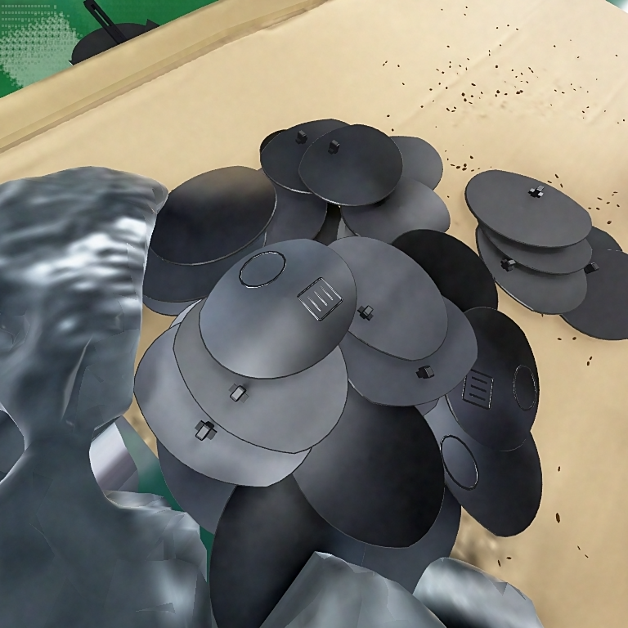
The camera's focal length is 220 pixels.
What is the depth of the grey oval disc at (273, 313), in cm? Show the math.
Actual span ~ 7.0 cm
Edge pixels: (211, 356), (347, 265)
Span in the image = sqrt((347 - 211)**2 + (356 - 265)**2) = 164 px
Depth = focal length * actual span / span in the image = 220 * 7.0 / 164 = 9.4 cm
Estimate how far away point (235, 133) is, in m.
0.145
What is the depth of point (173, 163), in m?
0.135
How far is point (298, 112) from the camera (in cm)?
15.6
